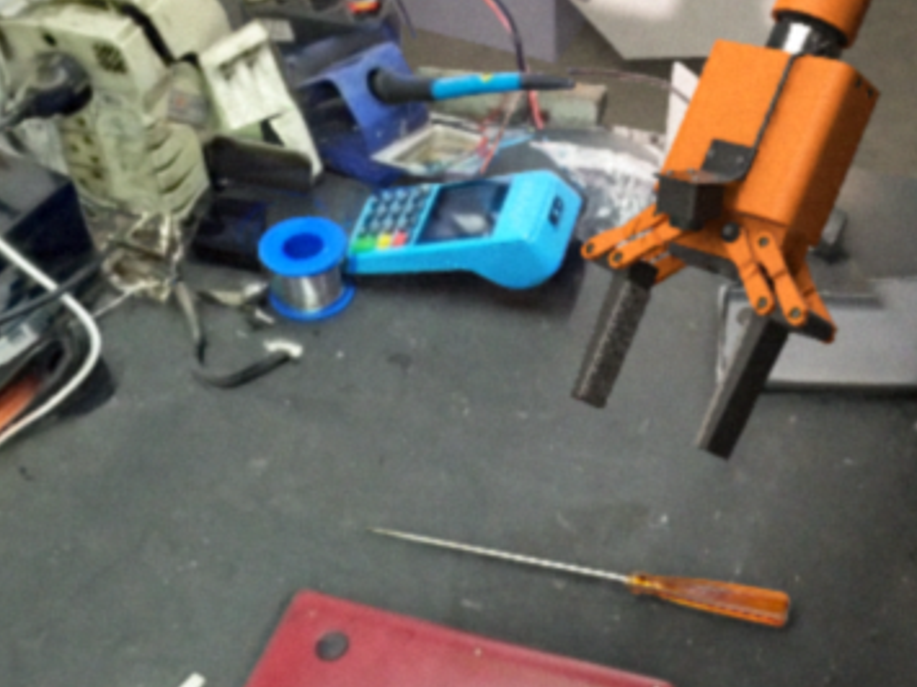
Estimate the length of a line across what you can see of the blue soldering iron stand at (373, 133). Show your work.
True size ≈ 9.8 cm
Endpoints: (341, 57), (394, 182)
Size in the image = sqrt((394 - 341)^2 + (182 - 57)^2) = 136 px
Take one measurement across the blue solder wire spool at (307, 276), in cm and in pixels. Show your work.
True size ≈ 7.2 cm
Endpoints: (298, 217), (315, 319)
Size in the image = sqrt((315 - 298)^2 + (319 - 217)^2) = 103 px
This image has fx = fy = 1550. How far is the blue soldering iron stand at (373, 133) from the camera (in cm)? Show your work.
Depth = focal length * true size / size in the image = 1550 * 9.8 / 136 = 111.7 cm
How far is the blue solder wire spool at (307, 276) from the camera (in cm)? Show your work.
Depth = focal length * true size / size in the image = 1550 * 7.2 / 103 = 108.3 cm
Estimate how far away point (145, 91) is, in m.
1.035
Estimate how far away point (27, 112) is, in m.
1.004
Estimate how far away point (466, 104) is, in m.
1.196
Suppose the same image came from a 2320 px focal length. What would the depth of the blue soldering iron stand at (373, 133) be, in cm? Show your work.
Depth = focal length * true size / size in the image = 2320 * 9.8 / 136 = 167.2 cm
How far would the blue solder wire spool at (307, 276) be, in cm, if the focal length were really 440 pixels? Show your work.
Depth = focal length * true size / size in the image = 440 * 7.2 / 103 = 30.8 cm
